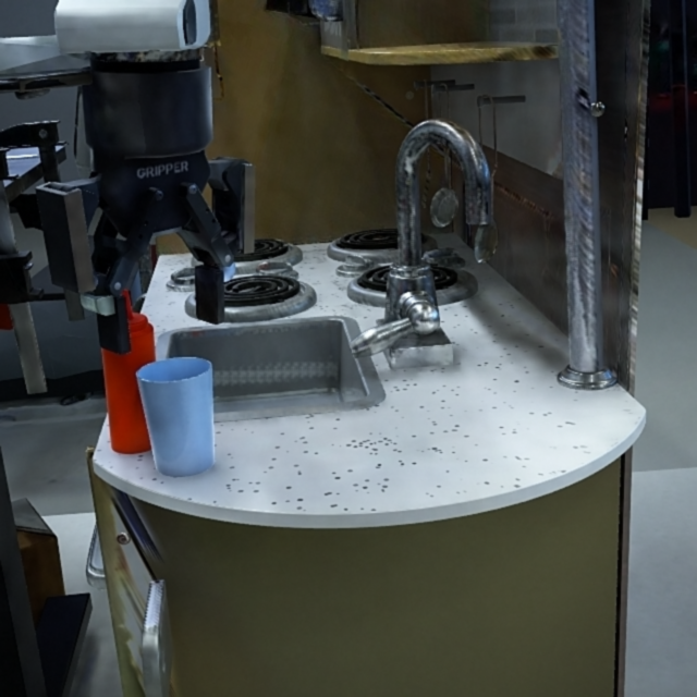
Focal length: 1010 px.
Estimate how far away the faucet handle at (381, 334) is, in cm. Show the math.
Real size ≈ 7.5 cm
Edges: (350, 350), (435, 307)
Apparent size = √((435 − 350)² + (350 − 307)²) = 95 px
Depth = focal length × real size / apparent size = 1010 × 7.5 / 95 = 79.7 cm
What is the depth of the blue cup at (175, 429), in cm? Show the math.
Real size ≈ 7.8 cm
Edges: (173, 358), (177, 476)
Apparent size = √((177 − 173)² + (476 − 358)²) = 118 px
Depth = focal length × real size / apparent size = 1010 × 7.8 / 118 = 66.8 cm
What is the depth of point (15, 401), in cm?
247.3
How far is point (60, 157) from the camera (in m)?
1.247
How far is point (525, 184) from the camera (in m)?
0.972
